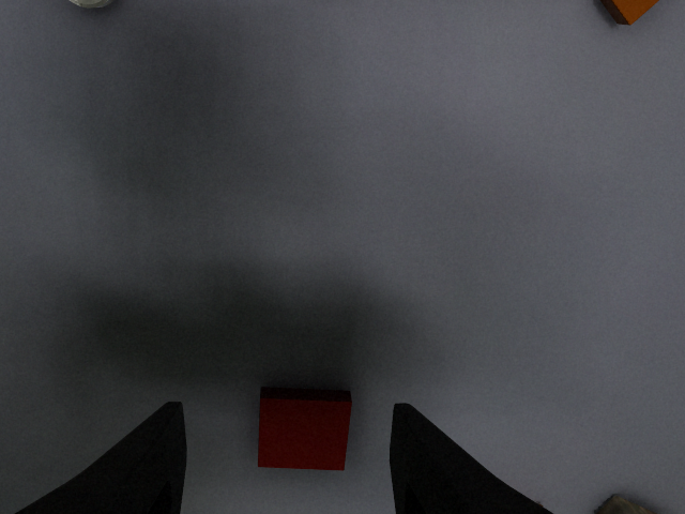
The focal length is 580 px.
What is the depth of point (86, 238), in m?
0.147
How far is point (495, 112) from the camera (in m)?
0.132
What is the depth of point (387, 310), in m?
0.154
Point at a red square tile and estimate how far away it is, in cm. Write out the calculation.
Position in the image: (294, 413)
Edge pixels: (259, 426), (348, 430)
Span in pixels = sqrt((348 - 259)**2 + (430 - 426)**2) = 89 px
True span ~ 2.6 cm
Distance = focal length * true span / span in pixels = 580 * 2.6 / 89 = 16.9 cm
